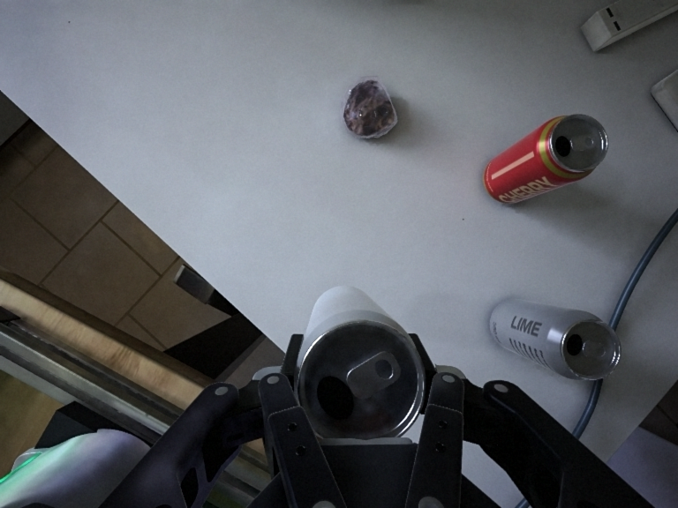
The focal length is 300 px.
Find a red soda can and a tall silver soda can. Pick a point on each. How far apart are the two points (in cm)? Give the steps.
Red soda can: pixel (541, 150), depth ≈ 28.6 cm
Tall silver soda can: pixel (355, 381), depth ≈ 12.7 cm
Offset in the image plane ≈ 24.1 cm
Depth offset = 28.6 − 12.7 = 15.9 cm
Distance = √(offset in the image plane² + depth offset²) = √(24.1² + 15.9²) = 28.9 cm
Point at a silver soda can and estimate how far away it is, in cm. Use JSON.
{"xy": [590, 346], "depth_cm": 27.2}
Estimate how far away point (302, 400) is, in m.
0.124
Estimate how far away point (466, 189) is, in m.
0.398
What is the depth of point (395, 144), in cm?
39.9
